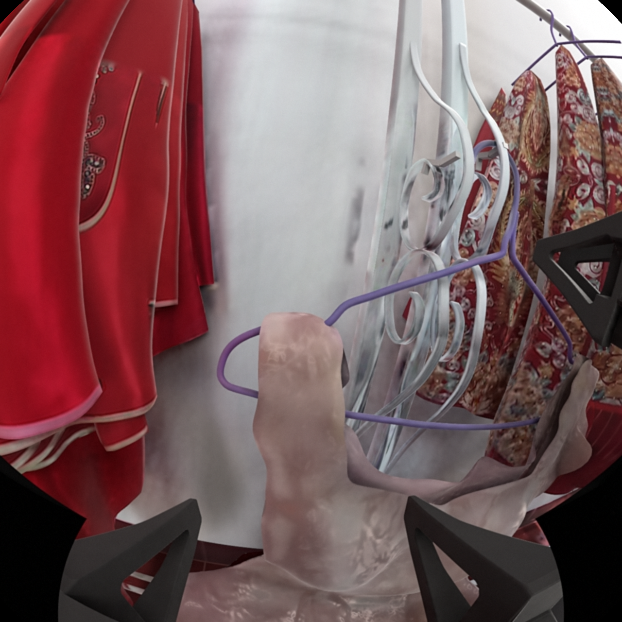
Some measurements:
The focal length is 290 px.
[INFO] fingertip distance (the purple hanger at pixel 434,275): 16 centimeters.
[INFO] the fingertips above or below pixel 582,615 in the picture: Above.
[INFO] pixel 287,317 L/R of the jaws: Left.
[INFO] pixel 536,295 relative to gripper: Right 19 centimeters, up 9 centimeters, forward 10 centimeters.
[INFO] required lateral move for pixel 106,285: Left.
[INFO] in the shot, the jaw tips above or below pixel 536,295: Below.
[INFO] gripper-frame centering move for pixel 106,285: Left 20 centimeters, up 10 centimeters.
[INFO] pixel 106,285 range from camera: 24 centimeters.
